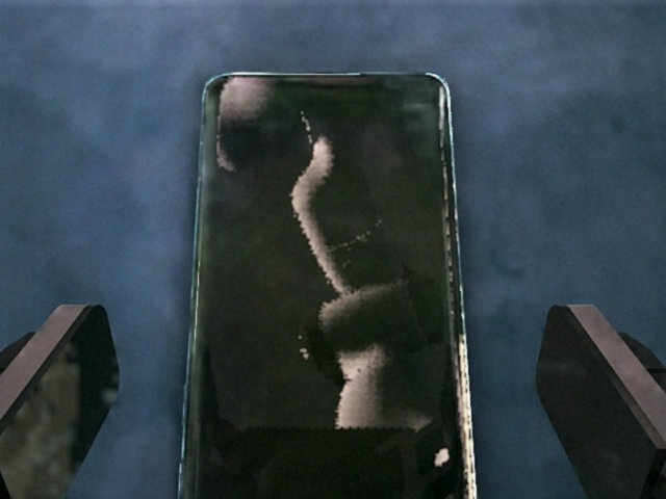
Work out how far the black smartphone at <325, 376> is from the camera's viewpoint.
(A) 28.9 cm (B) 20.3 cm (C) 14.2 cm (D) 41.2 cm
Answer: C
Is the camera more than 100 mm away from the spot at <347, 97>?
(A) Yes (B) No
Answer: A
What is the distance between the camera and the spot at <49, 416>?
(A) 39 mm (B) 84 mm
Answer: B
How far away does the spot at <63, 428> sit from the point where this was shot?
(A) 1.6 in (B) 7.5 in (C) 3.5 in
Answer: C
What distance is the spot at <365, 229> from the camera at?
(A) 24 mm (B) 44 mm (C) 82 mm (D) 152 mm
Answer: D
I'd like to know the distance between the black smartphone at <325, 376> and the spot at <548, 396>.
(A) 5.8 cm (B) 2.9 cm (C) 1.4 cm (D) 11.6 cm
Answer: A
